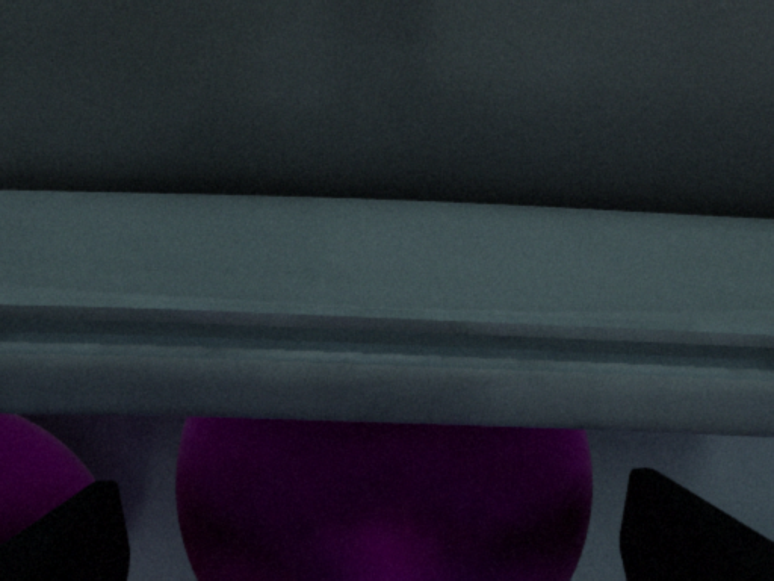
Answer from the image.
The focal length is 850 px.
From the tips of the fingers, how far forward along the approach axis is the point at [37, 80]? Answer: 0.038 meters
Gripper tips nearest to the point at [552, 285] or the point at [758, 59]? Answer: The point at [552, 285]
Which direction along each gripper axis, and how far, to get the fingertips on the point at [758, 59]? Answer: 0.059 meters to the right, 0.053 meters up, 0.039 meters forward
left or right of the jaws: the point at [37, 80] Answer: Left
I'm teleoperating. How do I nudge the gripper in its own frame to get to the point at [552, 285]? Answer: 0.023 meters to the right, 0.031 meters up, 0.006 meters forward
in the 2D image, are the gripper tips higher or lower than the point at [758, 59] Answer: Lower
